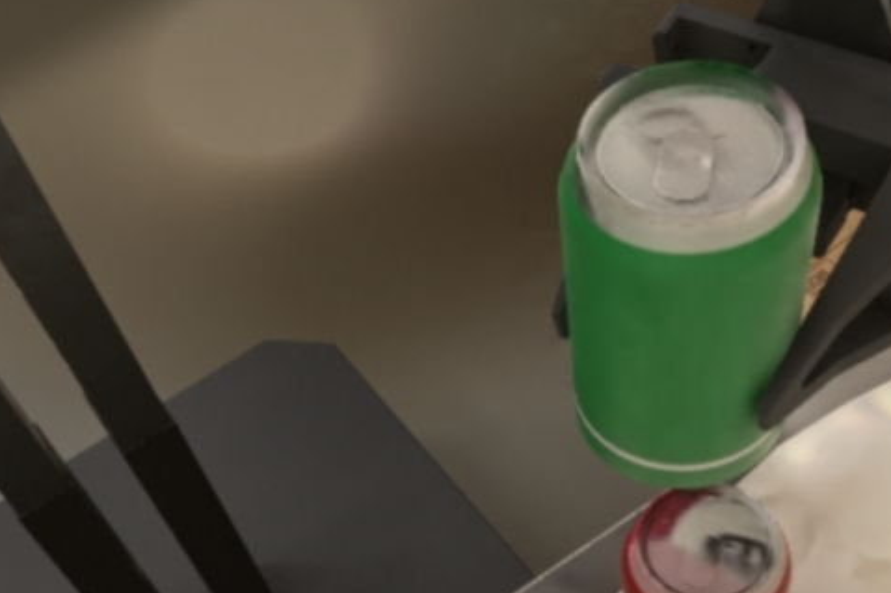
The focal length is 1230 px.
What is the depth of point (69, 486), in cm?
97.6
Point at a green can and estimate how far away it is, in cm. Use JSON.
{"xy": [679, 333], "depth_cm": 31.4}
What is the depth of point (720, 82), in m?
0.316
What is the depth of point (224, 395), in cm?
146.1
